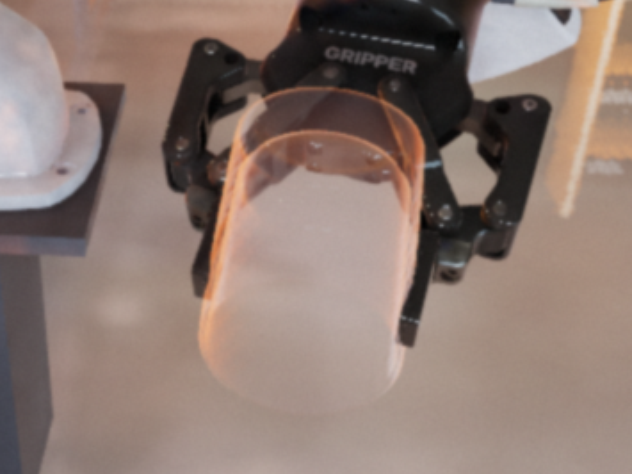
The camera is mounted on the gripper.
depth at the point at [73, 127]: 670 mm.
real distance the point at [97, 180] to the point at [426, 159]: 284 mm.
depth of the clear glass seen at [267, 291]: 360 mm.
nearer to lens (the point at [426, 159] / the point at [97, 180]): The point at [426, 159].
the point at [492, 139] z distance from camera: 427 mm.
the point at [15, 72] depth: 600 mm.
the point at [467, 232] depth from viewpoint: 401 mm.
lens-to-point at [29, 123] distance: 605 mm.
